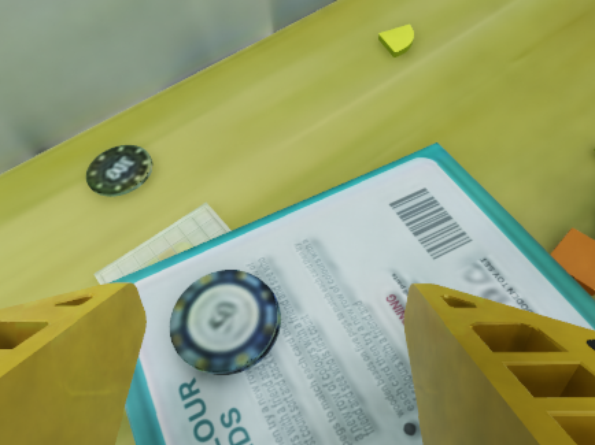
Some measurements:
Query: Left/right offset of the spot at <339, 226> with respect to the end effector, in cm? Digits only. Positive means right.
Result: +2.1
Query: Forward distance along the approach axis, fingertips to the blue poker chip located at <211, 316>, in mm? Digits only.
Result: 37
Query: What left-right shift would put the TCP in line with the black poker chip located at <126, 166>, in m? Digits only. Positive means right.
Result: -0.104
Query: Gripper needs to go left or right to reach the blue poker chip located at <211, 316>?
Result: left
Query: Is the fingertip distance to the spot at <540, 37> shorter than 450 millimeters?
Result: Yes
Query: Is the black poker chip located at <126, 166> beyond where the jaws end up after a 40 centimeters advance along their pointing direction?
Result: No
